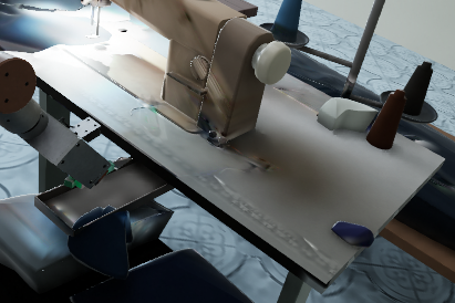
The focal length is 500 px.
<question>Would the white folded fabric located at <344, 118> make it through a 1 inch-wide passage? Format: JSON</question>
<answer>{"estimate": false}</answer>
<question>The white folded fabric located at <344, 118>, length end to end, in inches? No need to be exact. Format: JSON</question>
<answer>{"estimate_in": 5}</answer>
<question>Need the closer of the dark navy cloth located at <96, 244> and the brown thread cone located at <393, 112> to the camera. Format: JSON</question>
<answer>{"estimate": "dark navy cloth"}</answer>
